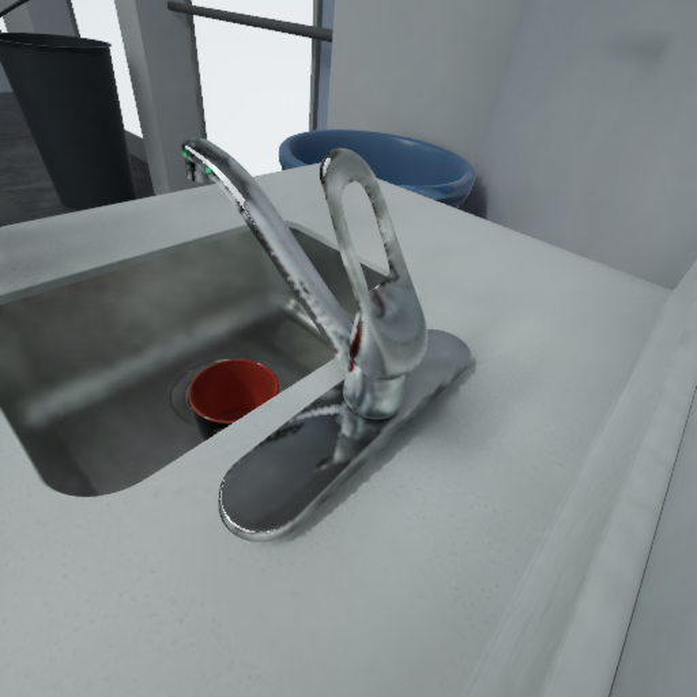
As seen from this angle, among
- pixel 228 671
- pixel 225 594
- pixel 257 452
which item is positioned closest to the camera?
pixel 228 671

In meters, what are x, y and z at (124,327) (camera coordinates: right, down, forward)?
(-0.275, -0.026, 0.488)

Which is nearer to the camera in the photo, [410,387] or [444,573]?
[444,573]

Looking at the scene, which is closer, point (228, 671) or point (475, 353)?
point (228, 671)

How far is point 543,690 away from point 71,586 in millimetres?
216

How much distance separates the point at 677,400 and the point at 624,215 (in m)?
0.539

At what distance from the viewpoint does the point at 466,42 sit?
1080 mm

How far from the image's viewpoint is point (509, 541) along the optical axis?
24.2 centimetres

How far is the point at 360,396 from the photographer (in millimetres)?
268

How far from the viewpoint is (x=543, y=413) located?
328 millimetres

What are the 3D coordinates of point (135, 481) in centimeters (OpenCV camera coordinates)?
(-21.7, 13.5, 40.4)

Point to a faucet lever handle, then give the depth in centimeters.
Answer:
(391,355), 22.7 centimeters

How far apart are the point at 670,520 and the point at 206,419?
335 millimetres

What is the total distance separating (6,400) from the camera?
16.17 inches

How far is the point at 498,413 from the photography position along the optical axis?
0.322 meters

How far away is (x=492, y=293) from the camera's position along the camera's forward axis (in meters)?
0.467

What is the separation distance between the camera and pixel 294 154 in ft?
3.670

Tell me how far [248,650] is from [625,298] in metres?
0.535
